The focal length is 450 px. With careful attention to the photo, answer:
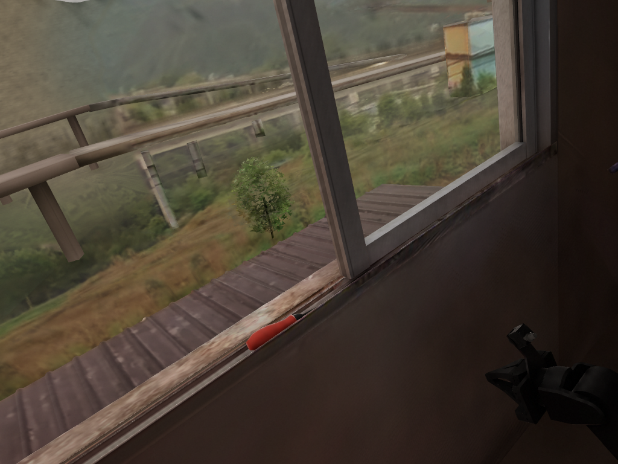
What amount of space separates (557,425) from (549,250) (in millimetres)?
554

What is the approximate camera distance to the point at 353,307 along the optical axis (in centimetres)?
75.9

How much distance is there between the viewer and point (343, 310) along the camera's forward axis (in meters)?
0.745

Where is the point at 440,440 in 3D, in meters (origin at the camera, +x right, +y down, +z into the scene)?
(0.304, 0.482, 1.032)

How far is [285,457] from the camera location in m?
0.730

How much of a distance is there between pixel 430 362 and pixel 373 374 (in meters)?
0.178

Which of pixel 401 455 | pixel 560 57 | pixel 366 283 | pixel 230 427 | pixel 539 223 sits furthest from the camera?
pixel 539 223

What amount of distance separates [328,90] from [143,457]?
22.54 inches

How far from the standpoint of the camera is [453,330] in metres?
0.972

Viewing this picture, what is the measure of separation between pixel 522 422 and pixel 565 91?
36.57 inches

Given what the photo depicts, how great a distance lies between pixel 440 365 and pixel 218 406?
21.21 inches

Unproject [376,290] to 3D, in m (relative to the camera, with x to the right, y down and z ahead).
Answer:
(0.120, 0.103, 0.787)

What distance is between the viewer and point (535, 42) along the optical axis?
101.8cm

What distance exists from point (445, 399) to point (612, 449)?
42.7 centimetres

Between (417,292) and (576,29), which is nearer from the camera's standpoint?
(417,292)

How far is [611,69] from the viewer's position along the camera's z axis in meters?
1.200

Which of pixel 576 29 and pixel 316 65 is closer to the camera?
pixel 316 65

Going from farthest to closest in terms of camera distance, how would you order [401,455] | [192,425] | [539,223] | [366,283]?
1. [539,223]
2. [401,455]
3. [366,283]
4. [192,425]

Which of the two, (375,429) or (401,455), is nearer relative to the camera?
(375,429)

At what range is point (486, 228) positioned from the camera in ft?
3.188

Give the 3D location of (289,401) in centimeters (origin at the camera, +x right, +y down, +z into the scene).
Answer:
(-3.0, 27.0, 71.1)

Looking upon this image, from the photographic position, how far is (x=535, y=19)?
0.998 metres

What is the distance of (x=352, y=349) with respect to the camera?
2.557 ft
